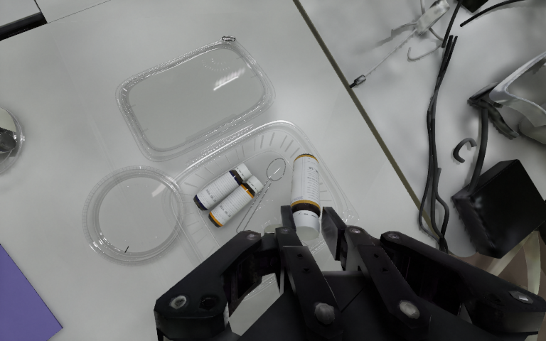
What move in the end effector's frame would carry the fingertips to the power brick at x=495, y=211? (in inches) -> 12 in to the right, 2 in down, 5 in forward
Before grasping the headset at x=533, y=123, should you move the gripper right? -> Yes
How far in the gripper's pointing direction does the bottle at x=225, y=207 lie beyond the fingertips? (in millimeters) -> 107 mm
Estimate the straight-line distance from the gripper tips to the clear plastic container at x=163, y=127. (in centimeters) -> 21 cm
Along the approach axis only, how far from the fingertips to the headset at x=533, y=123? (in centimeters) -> 18 cm
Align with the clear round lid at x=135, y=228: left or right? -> Left
